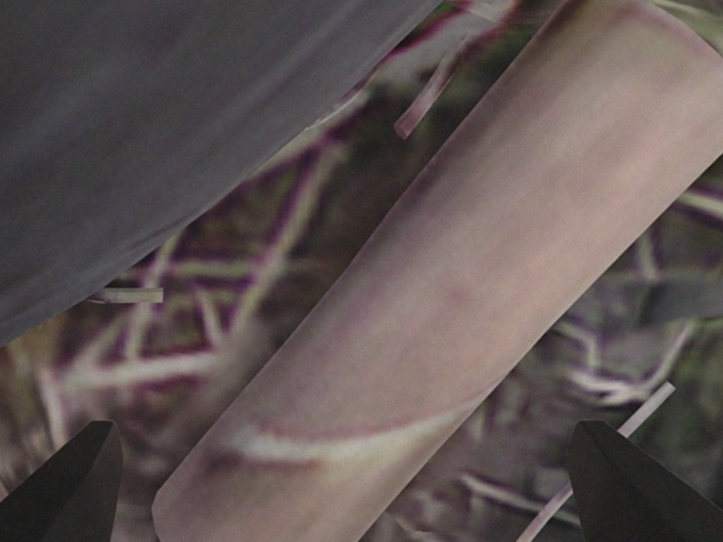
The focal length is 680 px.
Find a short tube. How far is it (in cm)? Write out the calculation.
Location: (410, 291)
Edges: (365, 243), (513, 367)
Apparent size = √((513 − 365)² + (367 − 243)²) = 193 px
Real size ≈ 3.7 cm
Distance = focal length × real size / apparent size = 680 × 3.7 / 193 = 13.0 cm
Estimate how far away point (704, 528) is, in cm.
9.1
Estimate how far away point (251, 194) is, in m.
0.151
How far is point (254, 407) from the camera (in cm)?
13.3
